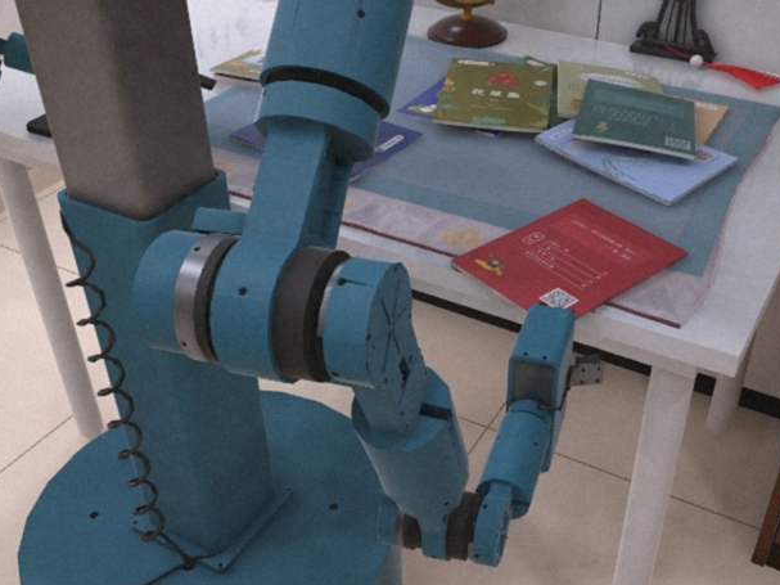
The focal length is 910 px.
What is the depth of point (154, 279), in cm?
52.0
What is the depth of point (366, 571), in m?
1.288
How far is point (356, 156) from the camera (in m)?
0.571
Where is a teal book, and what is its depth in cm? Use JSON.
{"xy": [641, 127], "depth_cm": 128.9}
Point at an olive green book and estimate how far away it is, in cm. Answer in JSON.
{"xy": [479, 91], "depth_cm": 141.0}
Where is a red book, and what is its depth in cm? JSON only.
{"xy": [590, 256], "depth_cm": 107.3}
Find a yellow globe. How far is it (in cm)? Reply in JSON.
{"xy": [487, 36], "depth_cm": 165.1}
